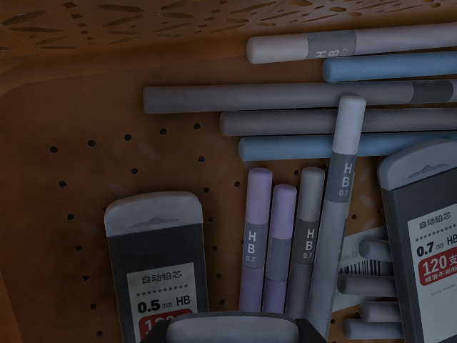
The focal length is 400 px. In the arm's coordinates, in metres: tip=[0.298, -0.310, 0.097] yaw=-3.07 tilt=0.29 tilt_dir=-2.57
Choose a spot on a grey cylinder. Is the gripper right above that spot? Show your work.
Grey cylinder: pixel (355, 109)
Going straight down, the gripper lands at: (201, 260)
Offset right in the image ≈ 0.053 m
Offset up in the image ≈ 0.053 m
Image right, in the arm's axes = (cos(yaw), sin(yaw)) = (cos(-3.07), sin(-3.07)) = (-0.997, -0.072)
Image up, in the arm's axes = (-sin(yaw), cos(yaw)) = (0.072, -0.997)
Move = offset right × image right + offset up × image up = 0.053 × (-0.997, -0.072) + 0.053 × (0.072, -0.997) = (-0.049, -0.057) m
Goal = tip + move = (0.298, -0.310) + (-0.049, -0.057) = (0.249, -0.367) m
Distance to move = √((-0.049)² + (-0.057)²) = 0.075 m
Lined up (within 0.02 m)? 0.075 ≥ 0.02, so no
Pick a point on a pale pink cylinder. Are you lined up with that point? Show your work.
Pale pink cylinder: pixel (347, 47)
Going straight down, the gripper lands at: (201, 260)
Offset right in the image ≈ 0.053 m
Offset up in the image ≈ 0.073 m
Image right, in the arm's axes = (cos(yaw), sin(yaw)) = (cos(-3.07), sin(-3.07)) = (-0.997, -0.072)
Image up, in the arm's axes = (-sin(yaw), cos(yaw)) = (0.072, -0.997)
Move = offset right × image right + offset up × image up = 0.053 × (-0.997, -0.072) + 0.073 × (0.072, -0.997) = (-0.048, -0.077) m
Goal = tip + move = (0.298, -0.310) + (-0.048, -0.077) = (0.250, -0.387) m
Distance to move = √((-0.048)² + (-0.077)²) = 0.091 m
Lined up (within 0.02 m)? 0.091 ≥ 0.02, so no
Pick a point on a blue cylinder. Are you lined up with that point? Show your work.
Blue cylinder: pixel (344, 73)
Going straight down, the gripper lands at: (201, 260)
Offset right in the image ≈ 0.054 m
Offset up in the image ≈ 0.064 m
Image right, in the arm's axes = (cos(yaw), sin(yaw)) = (cos(-3.07), sin(-3.07)) = (-0.997, -0.072)
Image up, in the arm's axes = (-sin(yaw), cos(yaw)) = (0.072, -0.997)
Move = offset right × image right + offset up × image up = 0.054 × (-0.997, -0.072) + 0.064 × (0.072, -0.997) = (-0.049, -0.068) m
Goal = tip + move = (0.298, -0.310) + (-0.049, -0.068) = (0.249, -0.378) m
Distance to move = √((-0.049)² + (-0.068)²) = 0.084 m
Lined up (within 0.02 m)? 0.084 ≥ 0.02, so no
